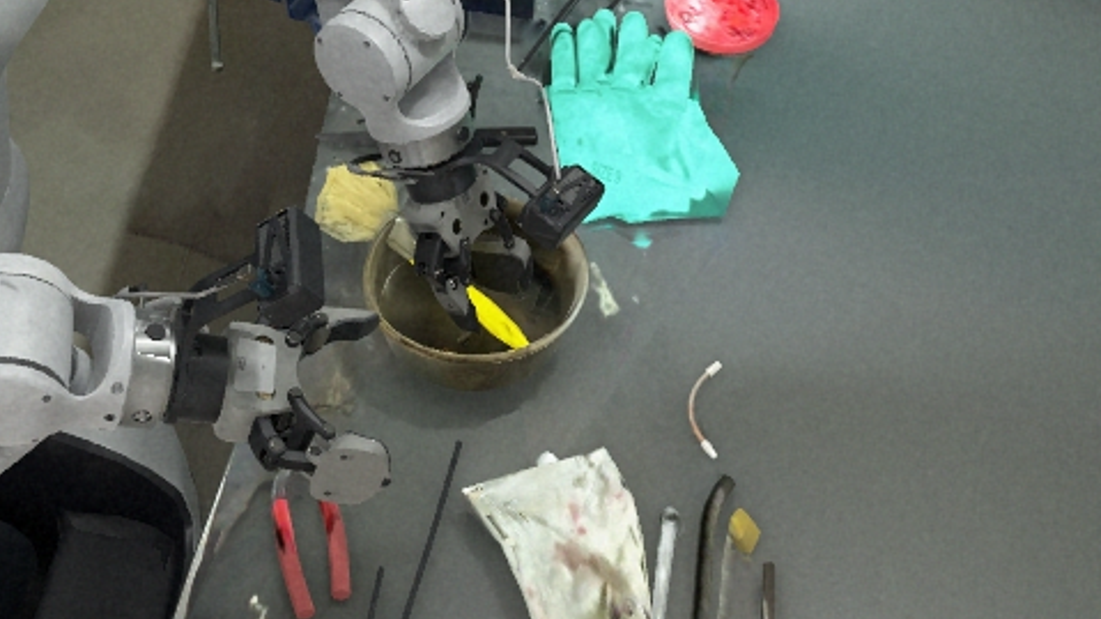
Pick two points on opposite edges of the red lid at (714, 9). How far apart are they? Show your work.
Physical span ≈ 10.6 cm
Endpoints: (667, 9), (778, 9)
Apparent span = 778 - 667 = 111 px
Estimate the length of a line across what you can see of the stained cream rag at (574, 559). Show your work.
Physical span ≈ 10.6 cm
Endpoints: (519, 585), (641, 529)
Apparent span = √((641 - 519)² + (585 - 529)²) = 134 px
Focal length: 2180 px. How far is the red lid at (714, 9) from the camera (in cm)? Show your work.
Depth = focal length × physical span / apparent span = 2180 × 10.6 / 111 = 208.2 cm
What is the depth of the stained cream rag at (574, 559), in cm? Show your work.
Depth = focal length × physical span / apparent span = 2180 × 10.6 / 134 = 172.4 cm
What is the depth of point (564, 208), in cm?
164.4
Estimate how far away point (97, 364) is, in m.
1.38
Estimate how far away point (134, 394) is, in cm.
133.3
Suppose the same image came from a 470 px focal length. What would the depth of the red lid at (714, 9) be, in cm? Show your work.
Depth = focal length × physical span / apparent span = 470 × 10.6 / 111 = 44.9 cm
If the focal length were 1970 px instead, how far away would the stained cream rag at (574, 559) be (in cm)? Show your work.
Depth = focal length × physical span / apparent span = 1970 × 10.6 / 134 = 155.8 cm
